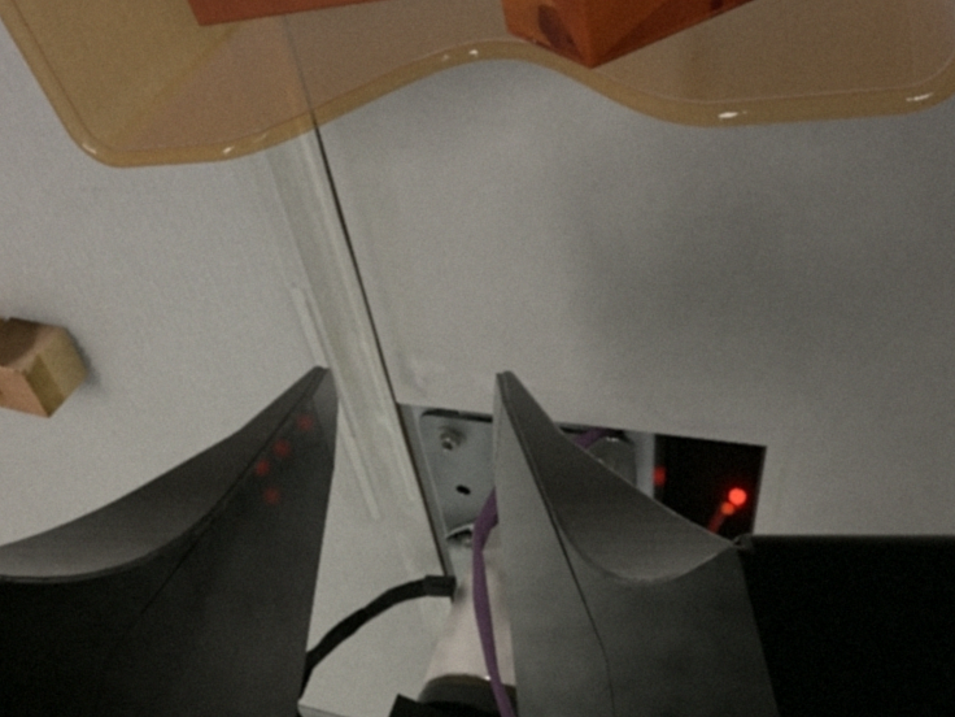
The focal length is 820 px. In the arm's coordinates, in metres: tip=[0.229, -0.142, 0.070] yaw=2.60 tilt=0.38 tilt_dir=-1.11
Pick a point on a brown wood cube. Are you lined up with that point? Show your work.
Brown wood cube: at (46, 365)
Spot straight below the gripper: (544, 112)
Offset right in the image ≈ -0.204 m
Offset up in the image ≈ -0.145 m
Image right, in the arm's axes = (cos(yaw), sin(yaw)) = (cos(2.60), sin(2.60)) = (-0.857, 0.516)
Image up, in the arm's axes = (-sin(yaw), cos(yaw)) = (-0.516, -0.857)
Move = offset right × image right + offset up × image up = -0.204 × (-0.857, 0.516) + (-0.145) × (-0.516, -0.857) = (0.250, 0.019) m
New position = tip + move = (0.229, -0.142) + (0.250, 0.019) = (0.479, -0.123) m
Distance to move = √(0.250² + 0.019²) = 0.251 m
Lined up (within 0.02 m)? 0.251 ≥ 0.02, so no
